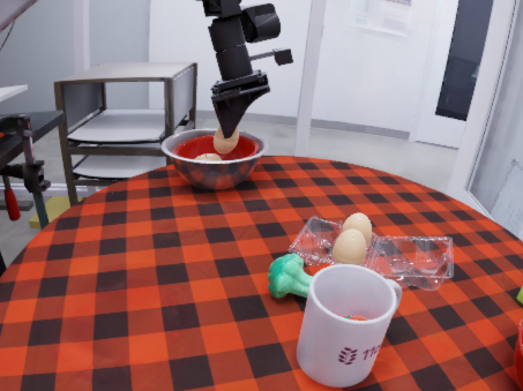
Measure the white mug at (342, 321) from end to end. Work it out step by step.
Real span ~ 12.2 cm
Endpoints: (317, 381), (365, 267)
Span in the image = sqrt((365 - 317)**2 + (381 - 267)**2) = 124 px
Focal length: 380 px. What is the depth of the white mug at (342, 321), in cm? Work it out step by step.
Depth = focal length * real span / span in the image = 380 * 12.2 / 124 = 37.4 cm
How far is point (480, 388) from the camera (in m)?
0.37
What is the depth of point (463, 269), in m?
0.56
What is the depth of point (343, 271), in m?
0.38
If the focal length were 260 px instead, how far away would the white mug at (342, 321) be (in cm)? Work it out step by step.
Depth = focal length * real span / span in the image = 260 * 12.2 / 124 = 25.6 cm
